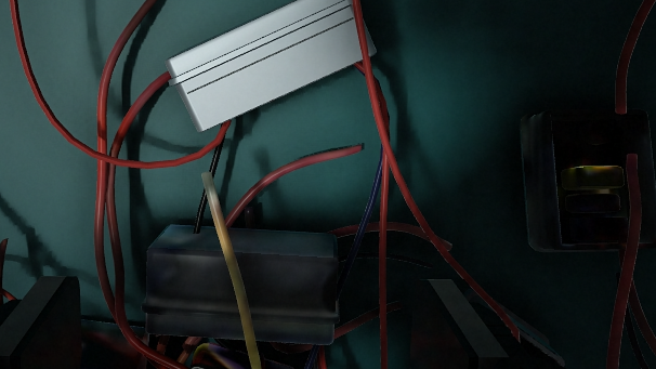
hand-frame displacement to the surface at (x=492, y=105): 6 cm to the right, then 4 cm up, then 4 cm forward
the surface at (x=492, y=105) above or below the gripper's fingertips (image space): above
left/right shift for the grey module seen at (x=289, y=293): 1 cm to the right
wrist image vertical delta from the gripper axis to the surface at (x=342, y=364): 3 cm down
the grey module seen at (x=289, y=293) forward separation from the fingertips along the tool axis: 1 cm
